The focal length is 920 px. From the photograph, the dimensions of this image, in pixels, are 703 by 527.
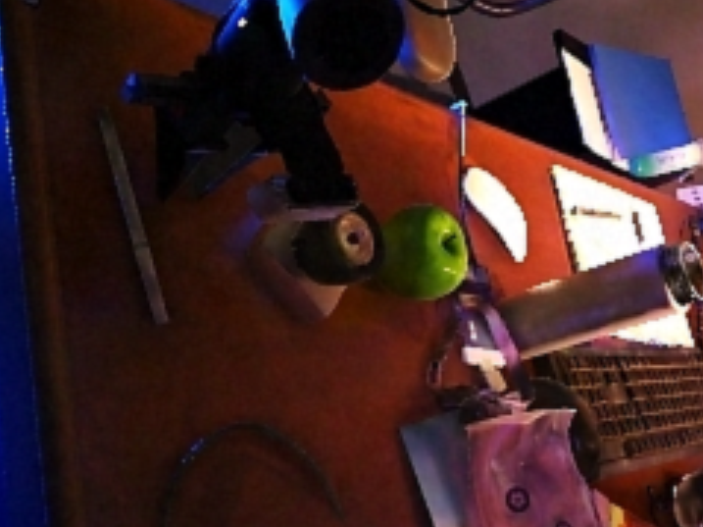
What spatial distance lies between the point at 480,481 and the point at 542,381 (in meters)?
0.181

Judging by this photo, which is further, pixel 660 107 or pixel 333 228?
pixel 660 107

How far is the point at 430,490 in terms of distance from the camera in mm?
741

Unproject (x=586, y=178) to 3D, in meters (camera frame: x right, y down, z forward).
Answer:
(0.305, -0.108, 1.198)

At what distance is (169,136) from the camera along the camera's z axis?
605 millimetres

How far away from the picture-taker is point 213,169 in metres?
0.628

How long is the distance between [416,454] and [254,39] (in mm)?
368

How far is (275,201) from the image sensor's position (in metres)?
0.527

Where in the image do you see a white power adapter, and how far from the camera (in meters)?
(307, 301), 0.677 meters

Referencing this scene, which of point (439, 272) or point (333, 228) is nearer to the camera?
point (333, 228)

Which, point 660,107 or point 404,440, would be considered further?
point 660,107

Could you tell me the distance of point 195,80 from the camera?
21.86 inches

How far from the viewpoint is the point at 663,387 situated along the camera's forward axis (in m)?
1.108

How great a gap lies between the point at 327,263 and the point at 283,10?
209 millimetres

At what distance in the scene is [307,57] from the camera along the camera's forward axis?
18.96 inches

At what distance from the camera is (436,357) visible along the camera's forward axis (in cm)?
81.1

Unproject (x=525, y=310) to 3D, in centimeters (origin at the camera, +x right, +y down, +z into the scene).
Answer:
(16.9, 4.7, 89.1)

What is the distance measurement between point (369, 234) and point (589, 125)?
3.260 ft
